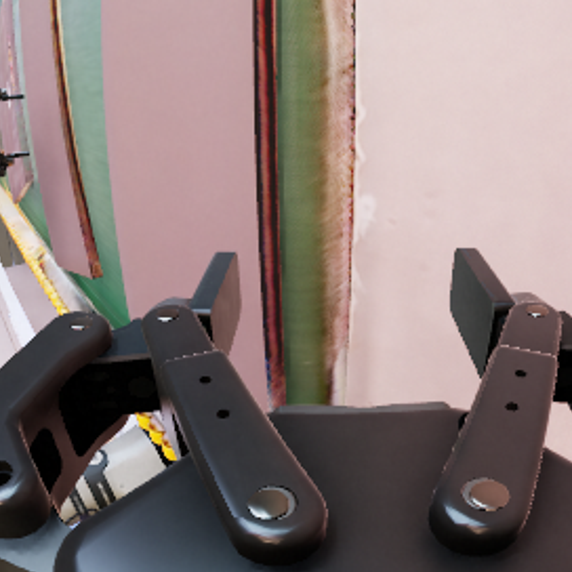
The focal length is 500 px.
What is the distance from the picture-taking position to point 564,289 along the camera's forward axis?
25.2cm

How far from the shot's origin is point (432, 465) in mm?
68

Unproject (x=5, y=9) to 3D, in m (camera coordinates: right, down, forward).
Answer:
(-0.767, -0.674, 1.019)

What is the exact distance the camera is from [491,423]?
2.60 inches

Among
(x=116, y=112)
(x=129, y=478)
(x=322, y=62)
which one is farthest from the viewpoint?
(x=129, y=478)

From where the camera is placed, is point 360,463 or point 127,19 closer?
point 360,463

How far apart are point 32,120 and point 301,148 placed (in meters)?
0.803

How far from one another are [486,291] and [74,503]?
2.798 ft

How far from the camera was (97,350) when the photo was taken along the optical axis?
0.098m

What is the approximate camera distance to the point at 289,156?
33.8 centimetres

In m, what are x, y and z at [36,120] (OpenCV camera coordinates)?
(-0.497, -0.297, 0.853)

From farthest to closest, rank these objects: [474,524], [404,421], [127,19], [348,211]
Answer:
[127,19] → [348,211] → [404,421] → [474,524]

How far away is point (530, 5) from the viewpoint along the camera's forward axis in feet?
0.679

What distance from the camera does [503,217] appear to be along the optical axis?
0.269 meters

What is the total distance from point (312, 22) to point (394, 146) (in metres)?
0.101

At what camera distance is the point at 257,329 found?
388 millimetres

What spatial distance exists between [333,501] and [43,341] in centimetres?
6.5

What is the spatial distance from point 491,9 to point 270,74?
14.9 centimetres

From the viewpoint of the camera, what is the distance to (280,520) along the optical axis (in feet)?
0.179

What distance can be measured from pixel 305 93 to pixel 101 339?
0.867ft

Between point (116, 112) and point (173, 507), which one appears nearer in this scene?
point (173, 507)

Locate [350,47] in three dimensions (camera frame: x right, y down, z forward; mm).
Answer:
(44, -165, 315)

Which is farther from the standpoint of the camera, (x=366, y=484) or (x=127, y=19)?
(x=127, y=19)
